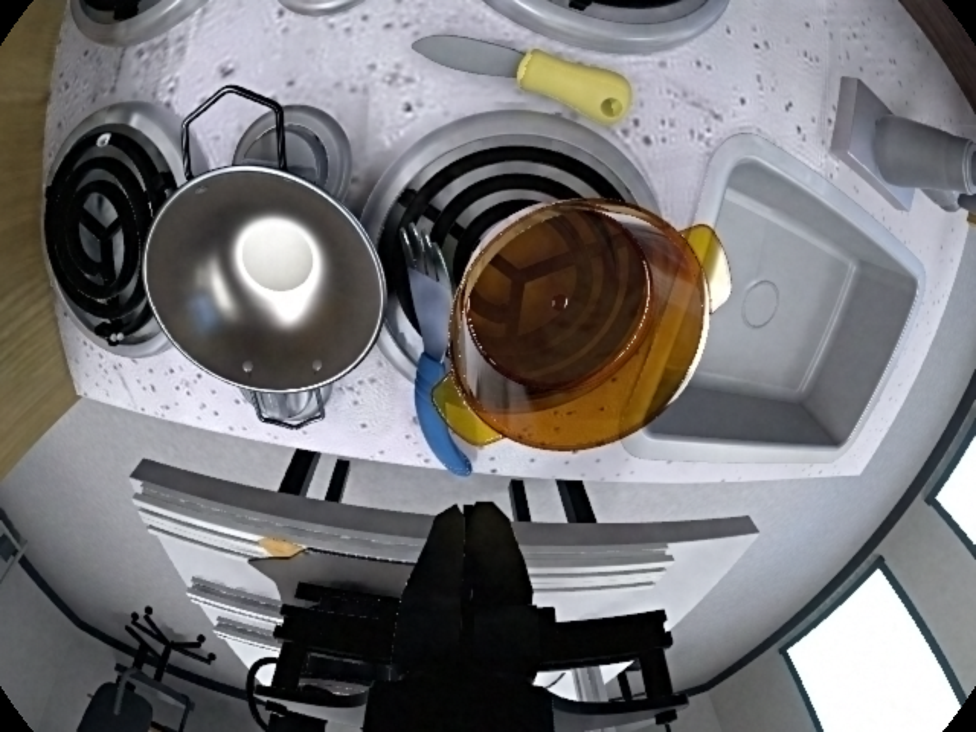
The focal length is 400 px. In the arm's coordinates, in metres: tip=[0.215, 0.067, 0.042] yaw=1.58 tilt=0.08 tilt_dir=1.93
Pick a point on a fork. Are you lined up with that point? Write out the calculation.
Fork: at (429, 369)
Where the gripper would land: (465, 400)
Gap right in the picture ≈ -0.013 m
Gap up in the picture ≈ 0.026 m
Picture right, in the arm's axes = (cos(yaw), sin(yaw)) = (cos(1.58), sin(1.58)) = (-0.009, 1.000)
Picture up, in the arm's axes = (-sin(yaw), cos(yaw)) = (-1.000, -0.009)
Move = gap right · picture right + gap up · picture up = -0.013 · (-0.009, 1.000) + 0.026 · (-1.000, -0.009) = (-0.026, -0.013) m
New position = tip + move = (0.215, 0.067) + (-0.026, -0.013) = (0.189, 0.054) m
Distance to move = √((-0.026)² + (-0.013)²) = 0.029 m
Lined up (within 0.02 m)? 0.029 ≥ 0.02, so no
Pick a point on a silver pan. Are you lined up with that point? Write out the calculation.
Silver pan: at (253, 240)
Where the gripper would land: (465, 400)
Gap right in the picture ≈ -0.084 m
Gap up in the picture ≈ 0.078 m
Picture right, in the arm's axes = (cos(yaw), sin(yaw)) = (cos(1.58), sin(1.58)) = (-0.009, 1.000)
Picture up, in the arm's axes = (-sin(yaw), cos(yaw)) = (-1.000, -0.009)
Move = gap right · picture right + gap up · picture up = -0.084 · (-0.009, 1.000) + 0.078 · (-1.000, -0.009) = (-0.077, -0.085) m
New position = tip + move = (0.215, 0.067) + (-0.077, -0.085) = (0.138, -0.018) m
Distance to move = √((-0.077)² + (-0.085)²) = 0.115 m
Lined up (within 0.02 m)? 0.115 ≥ 0.02, so no
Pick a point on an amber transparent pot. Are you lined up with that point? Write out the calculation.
Amber transparent pot: at (539, 369)
Where the gripper would land: (465, 400)
Gap right in the picture ≈ 0.031 m
Gap up in the picture ≈ 0.019 m
Picture right, in the arm's axes = (cos(yaw), sin(yaw)) = (cos(1.58), sin(1.58)) = (-0.009, 1.000)
Picture up, in the arm's axes = (-sin(yaw), cos(yaw)) = (-1.000, -0.009)
Move = gap right · picture right + gap up · picture up = 0.031 · (-0.009, 1.000) + 0.019 · (-1.000, -0.009) = (-0.019, 0.031) m
New position = tip + move = (0.215, 0.067) + (-0.019, 0.031) = (0.196, 0.098) m
Distance to move = √((-0.019)² + 0.031²) = 0.036 m
Lined up (within 0.02 m)? 0.036 ≥ 0.02, so no
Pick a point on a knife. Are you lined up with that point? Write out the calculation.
Knife: at (529, 75)
Where the gripper would land: (465, 400)
Gap right in the picture ≈ 0.025 m
Gap up in the picture ≈ 0.134 m
Picture right, in the arm's axes = (cos(yaw), sin(yaw)) = (cos(1.58), sin(1.58)) = (-0.009, 1.000)
Picture up, in the arm's axes = (-sin(yaw), cos(yaw)) = (-1.000, -0.009)
Move = gap right · picture right + gap up · picture up = 0.025 · (-0.009, 1.000) + 0.134 · (-1.000, -0.009) = (-0.134, 0.024) m
New position = tip + move = (0.215, 0.067) + (-0.134, 0.024) = (0.081, 0.091) m
Distance to move = √((-0.134)² + 0.024²) = 0.136 m
Lined up (within 0.02 m)? 0.136 ≥ 0.02, so no
